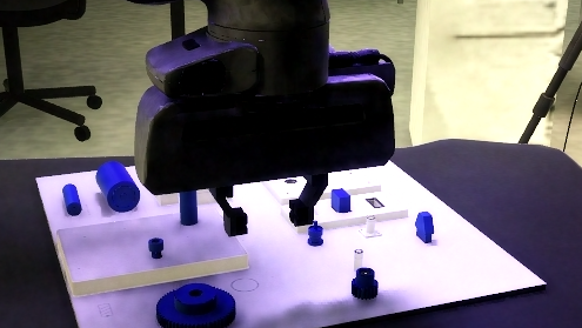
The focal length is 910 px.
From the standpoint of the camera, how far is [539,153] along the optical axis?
1.086 metres

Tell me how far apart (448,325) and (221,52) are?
11.22 inches

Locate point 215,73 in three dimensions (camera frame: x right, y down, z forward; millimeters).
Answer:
(-51, -62, 628)

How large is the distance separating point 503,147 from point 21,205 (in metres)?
0.558

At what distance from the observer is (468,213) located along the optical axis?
923 millimetres

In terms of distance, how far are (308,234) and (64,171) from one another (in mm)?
329

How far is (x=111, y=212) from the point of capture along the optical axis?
90.5 centimetres

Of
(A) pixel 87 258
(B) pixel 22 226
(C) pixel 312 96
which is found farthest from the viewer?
(B) pixel 22 226

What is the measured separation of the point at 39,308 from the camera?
74.4 cm

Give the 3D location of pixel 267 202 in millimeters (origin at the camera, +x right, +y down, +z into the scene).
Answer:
(-24, 39, 929)

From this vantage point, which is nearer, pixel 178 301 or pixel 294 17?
pixel 294 17

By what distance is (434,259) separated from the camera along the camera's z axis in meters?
0.816

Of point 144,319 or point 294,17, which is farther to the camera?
point 144,319

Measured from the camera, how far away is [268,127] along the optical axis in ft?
2.221

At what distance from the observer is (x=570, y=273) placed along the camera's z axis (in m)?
0.806

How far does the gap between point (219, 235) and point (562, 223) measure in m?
0.342

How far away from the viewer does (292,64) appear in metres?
0.634
